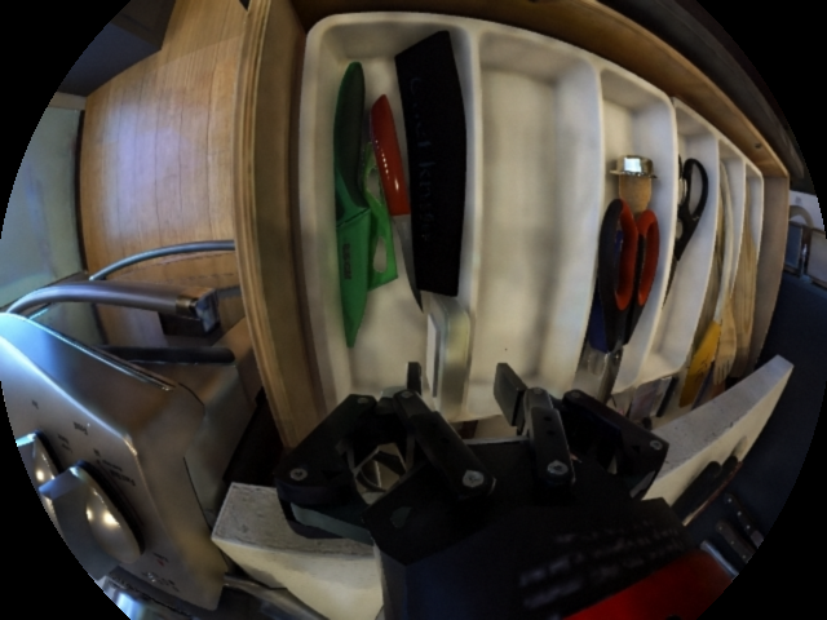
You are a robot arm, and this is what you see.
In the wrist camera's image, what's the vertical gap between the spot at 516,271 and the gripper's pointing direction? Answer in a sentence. Shift 58 mm up to line up.
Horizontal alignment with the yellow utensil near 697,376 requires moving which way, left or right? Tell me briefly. My answer: right.
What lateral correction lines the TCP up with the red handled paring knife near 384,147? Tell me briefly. Estimate: 44 mm left.
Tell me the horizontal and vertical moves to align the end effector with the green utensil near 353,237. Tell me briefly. Just 65 mm left and 82 mm up.
